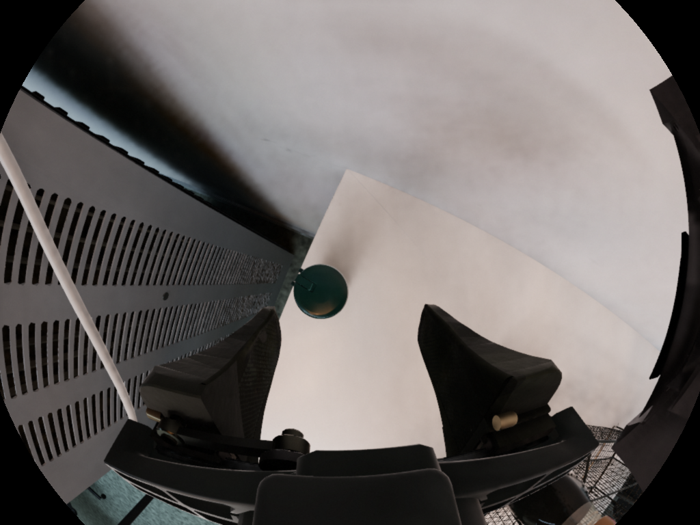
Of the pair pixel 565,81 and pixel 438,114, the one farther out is pixel 438,114.
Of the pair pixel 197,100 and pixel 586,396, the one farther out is pixel 586,396.
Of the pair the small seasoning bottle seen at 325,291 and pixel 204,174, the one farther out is pixel 204,174.
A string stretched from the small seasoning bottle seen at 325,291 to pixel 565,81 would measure 179 millimeters.
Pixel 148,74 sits 162 millimeters from the camera.
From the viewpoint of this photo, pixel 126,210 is 174 millimeters away.
